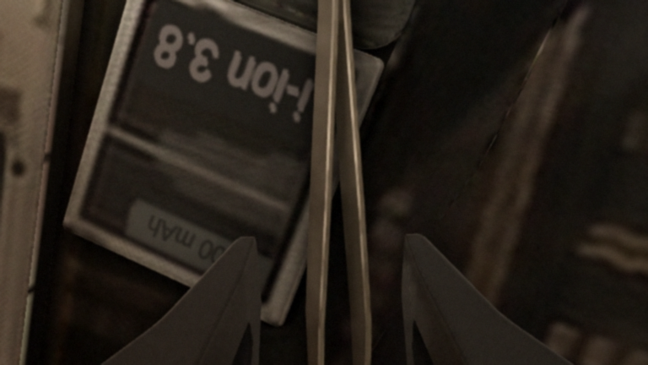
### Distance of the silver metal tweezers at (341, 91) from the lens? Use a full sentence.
The silver metal tweezers at (341, 91) have a depth from the camera of 125 mm.

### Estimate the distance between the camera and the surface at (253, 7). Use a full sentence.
The surface at (253, 7) is at a depth of 134 mm.

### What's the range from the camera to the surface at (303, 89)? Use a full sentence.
Along the camera's viewing axis, the surface at (303, 89) is 133 mm out.

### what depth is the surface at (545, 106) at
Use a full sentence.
From where the picture was taken, the surface at (545, 106) is about 128 mm away.

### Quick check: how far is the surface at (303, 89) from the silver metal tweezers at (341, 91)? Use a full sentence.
Between the surface at (303, 89) and the silver metal tweezers at (341, 91), the distance is 11 mm.

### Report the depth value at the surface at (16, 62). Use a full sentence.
From the lens, the surface at (16, 62) is about 140 mm away.

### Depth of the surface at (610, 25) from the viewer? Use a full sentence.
The image puts the surface at (610, 25) at a depth of 124 mm.

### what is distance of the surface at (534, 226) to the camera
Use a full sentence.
In this image, the depth of the surface at (534, 226) is roughly 131 mm.

